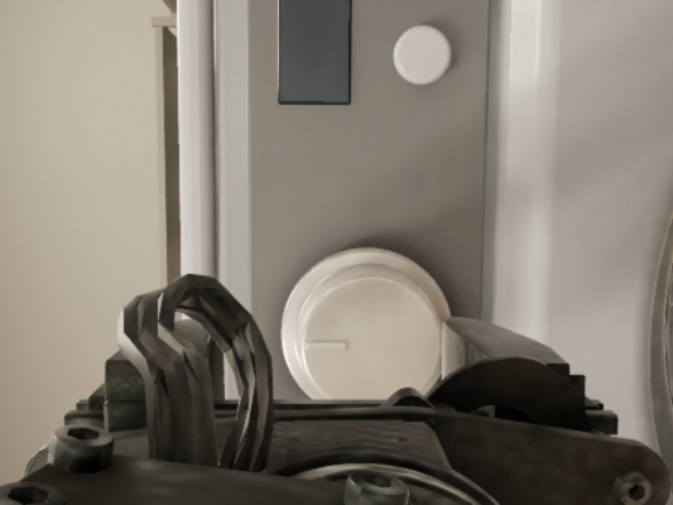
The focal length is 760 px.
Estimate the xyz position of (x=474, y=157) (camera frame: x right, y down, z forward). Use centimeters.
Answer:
(4.0, -2.8, 22.2)

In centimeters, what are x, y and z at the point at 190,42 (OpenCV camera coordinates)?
(-4.1, -6.0, 21.4)

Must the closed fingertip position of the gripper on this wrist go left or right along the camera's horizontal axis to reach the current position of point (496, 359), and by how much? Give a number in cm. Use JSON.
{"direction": "right", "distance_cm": 2.7}

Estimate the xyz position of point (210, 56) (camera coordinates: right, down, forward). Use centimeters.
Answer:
(-3.6, -5.6, 21.7)

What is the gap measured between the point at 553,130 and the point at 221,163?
9.4cm

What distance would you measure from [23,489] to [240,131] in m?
0.178

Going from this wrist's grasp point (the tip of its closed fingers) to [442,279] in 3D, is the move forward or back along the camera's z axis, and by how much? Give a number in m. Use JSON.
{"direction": "forward", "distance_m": 0.040}

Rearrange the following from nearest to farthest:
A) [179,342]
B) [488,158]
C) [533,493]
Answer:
[179,342] < [533,493] < [488,158]

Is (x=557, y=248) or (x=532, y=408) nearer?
(x=532, y=408)

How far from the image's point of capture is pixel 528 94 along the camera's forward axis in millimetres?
213

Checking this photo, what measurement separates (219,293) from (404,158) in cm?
13.4

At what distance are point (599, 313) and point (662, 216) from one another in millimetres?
32

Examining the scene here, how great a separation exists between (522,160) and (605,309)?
0.048 m

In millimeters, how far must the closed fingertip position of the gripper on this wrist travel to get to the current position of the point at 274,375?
45

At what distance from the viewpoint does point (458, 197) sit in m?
0.223

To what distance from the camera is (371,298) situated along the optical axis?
206 mm

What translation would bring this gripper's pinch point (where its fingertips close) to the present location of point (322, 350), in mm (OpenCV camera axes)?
(-4, -4, 20)

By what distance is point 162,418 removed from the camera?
0.221 feet

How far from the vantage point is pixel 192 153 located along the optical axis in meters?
0.218

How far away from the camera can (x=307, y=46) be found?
8.45 inches

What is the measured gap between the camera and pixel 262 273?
22.3 centimetres

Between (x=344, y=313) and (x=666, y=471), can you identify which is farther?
(x=344, y=313)

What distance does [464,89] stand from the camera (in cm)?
22.0

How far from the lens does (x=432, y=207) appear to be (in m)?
0.223

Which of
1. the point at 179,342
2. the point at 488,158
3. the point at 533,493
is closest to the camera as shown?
the point at 179,342

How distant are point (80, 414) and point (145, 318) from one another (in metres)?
0.065

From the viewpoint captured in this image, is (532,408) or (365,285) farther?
(365,285)
